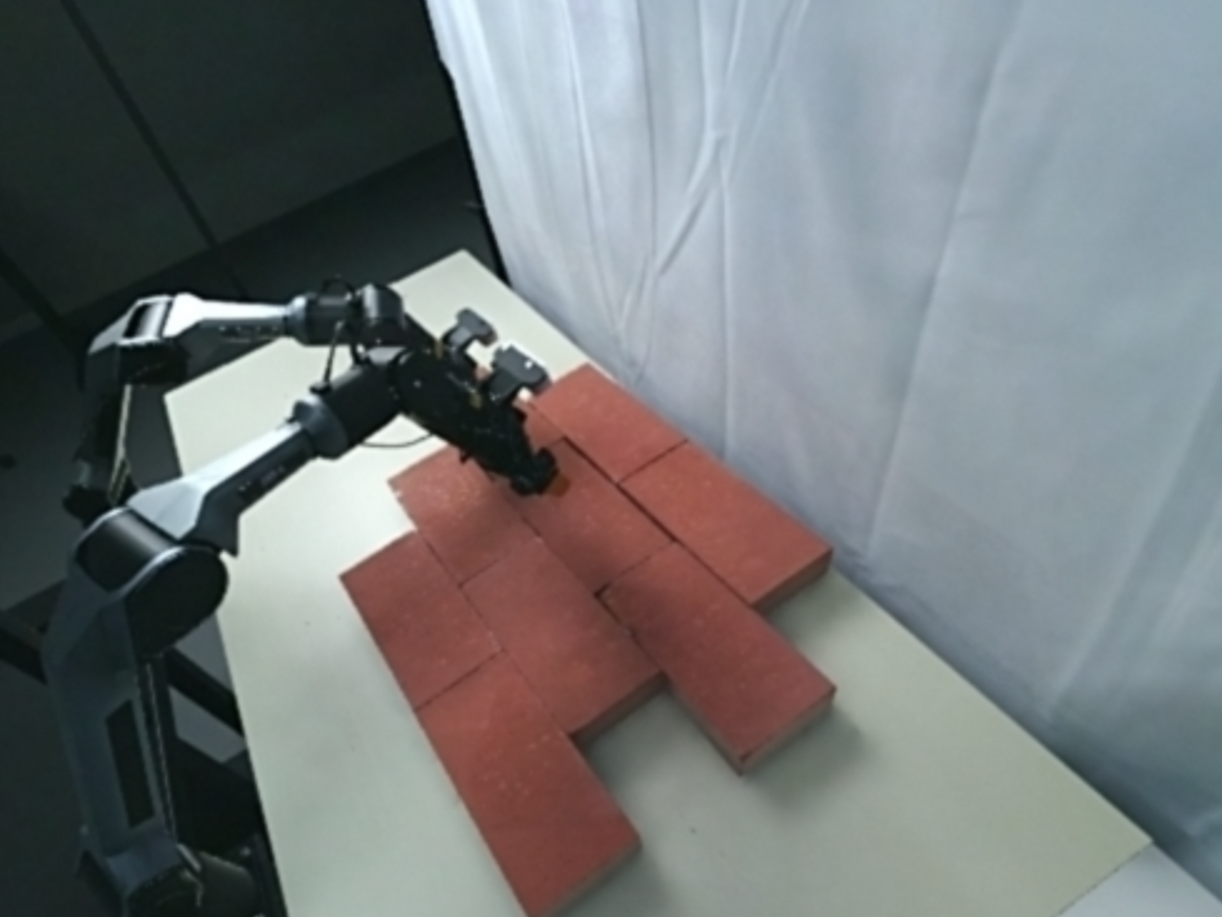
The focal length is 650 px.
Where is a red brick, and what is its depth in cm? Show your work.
Pixel: (748, 688)
Edges: (641, 562), (791, 737)
Size in the image = √((791 − 641)² + (737 − 562)²) = 230 px
True size ≈ 24.0 cm
Distance from the camera = focal length × true size ÷ size in the image = 650 × 24.0 ÷ 230 = 67.8 cm
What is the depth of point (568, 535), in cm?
81.1
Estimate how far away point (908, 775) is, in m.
0.611
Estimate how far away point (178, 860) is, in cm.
52.0
